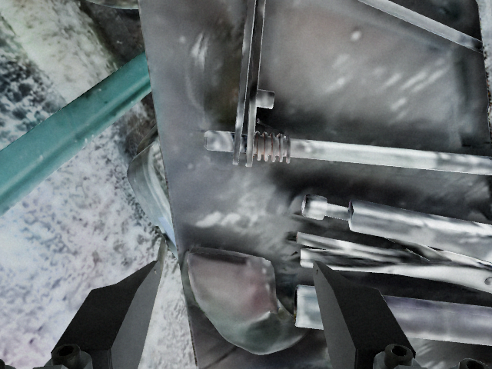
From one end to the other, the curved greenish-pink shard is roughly 9.0 centimetres.
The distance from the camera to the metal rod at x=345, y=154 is 23.8 centimetres.
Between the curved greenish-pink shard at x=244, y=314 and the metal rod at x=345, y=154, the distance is 12.3 centimetres.
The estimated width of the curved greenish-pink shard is 5.4 centimetres.
